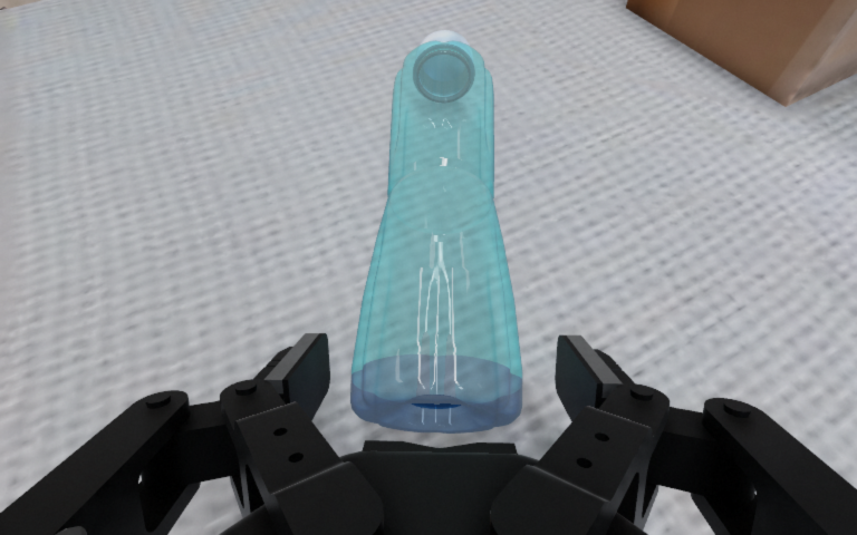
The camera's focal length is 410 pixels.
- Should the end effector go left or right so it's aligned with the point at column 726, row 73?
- Right
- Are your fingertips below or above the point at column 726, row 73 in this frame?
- Below
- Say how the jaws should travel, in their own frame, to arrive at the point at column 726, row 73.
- Right 210 millimeters / up 139 millimeters / forward 200 millimeters
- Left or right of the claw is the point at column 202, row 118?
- Left
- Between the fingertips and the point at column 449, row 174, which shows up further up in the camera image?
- The point at column 449, row 174
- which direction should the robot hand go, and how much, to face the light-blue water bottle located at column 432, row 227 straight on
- Left 4 millimeters / up 44 millimeters
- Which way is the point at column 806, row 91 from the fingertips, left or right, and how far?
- Right 249 millimeters
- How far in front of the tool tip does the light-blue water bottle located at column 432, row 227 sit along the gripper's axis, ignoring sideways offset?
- 19 millimeters
